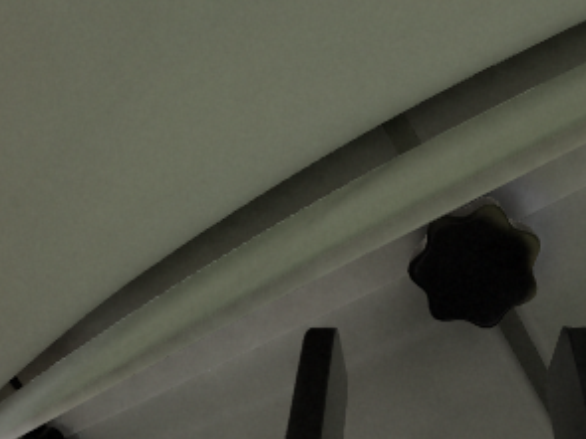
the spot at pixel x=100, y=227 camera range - 13.3cm
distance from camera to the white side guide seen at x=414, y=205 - 6.2cm
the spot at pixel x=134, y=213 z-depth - 12.9cm
